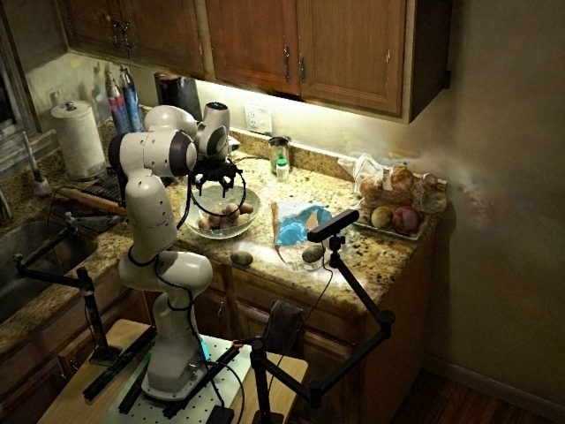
Say the depth of point (356, 162).

2.53 m.

What's the camera's distance to the dish brush at pixel (41, 191)?

2.67 m.

Where along the depth axis is the yellow-green round produce at pixel (382, 213), counting from the camera?

2.29 m.

For the log: distance between point (482, 261) and the yellow-green round produce at pixel (382, 213)?

0.50 m.

Would point (395, 352) be farther from the viewpoint than point (333, 302)?

Yes.

Given point (482, 261) and point (366, 317), return the one closer to the camera.

Point (366, 317).

Camera distance of point (430, 236)?

2.51 m.

